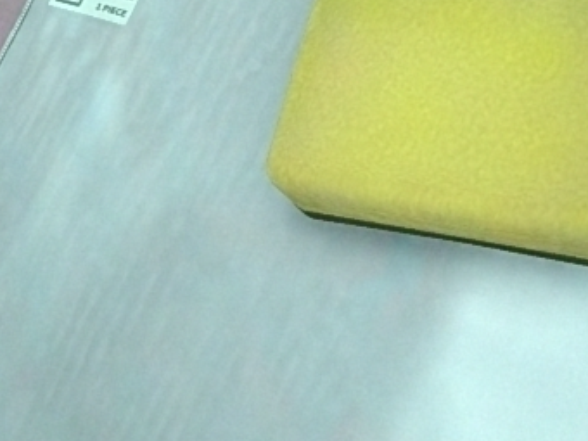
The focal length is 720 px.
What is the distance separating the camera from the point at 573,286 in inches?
7.99

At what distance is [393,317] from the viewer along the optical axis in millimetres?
217

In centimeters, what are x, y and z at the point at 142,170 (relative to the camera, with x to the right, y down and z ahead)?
(-5.8, -1.9, 26.9)

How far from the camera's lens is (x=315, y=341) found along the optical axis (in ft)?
0.741

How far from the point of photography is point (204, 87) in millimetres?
269

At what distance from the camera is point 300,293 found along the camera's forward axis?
0.233m

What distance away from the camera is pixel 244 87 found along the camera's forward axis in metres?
0.262

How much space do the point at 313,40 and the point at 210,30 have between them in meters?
0.072

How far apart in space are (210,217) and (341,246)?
0.050 metres

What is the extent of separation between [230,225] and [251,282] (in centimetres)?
2.2

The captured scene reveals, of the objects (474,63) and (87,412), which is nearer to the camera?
(474,63)

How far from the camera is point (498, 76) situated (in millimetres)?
192

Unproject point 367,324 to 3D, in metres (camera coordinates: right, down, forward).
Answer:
(0.021, 0.030, 0.220)

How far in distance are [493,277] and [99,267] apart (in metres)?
0.139

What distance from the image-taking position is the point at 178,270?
9.92 inches

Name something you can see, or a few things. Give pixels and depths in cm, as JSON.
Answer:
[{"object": "yellow sponge", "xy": [424, 108], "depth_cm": 19.8}]
